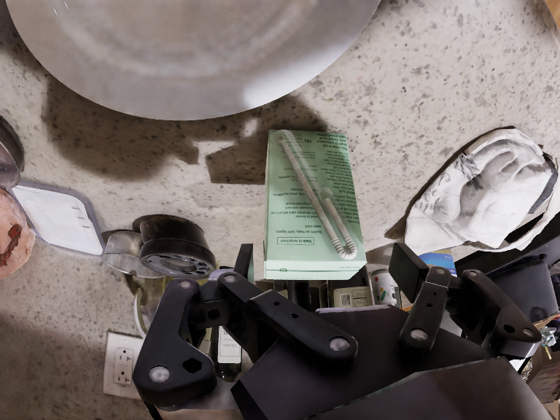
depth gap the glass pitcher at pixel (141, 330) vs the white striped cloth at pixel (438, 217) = 6.1 cm.
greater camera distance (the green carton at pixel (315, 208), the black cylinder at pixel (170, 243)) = The black cylinder.
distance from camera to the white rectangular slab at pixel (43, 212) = 28.8 cm.
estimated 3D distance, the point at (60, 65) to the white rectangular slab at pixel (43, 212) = 28.6 cm.
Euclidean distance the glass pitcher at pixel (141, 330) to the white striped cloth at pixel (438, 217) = 44.7 cm.
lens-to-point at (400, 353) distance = 6.9 cm.
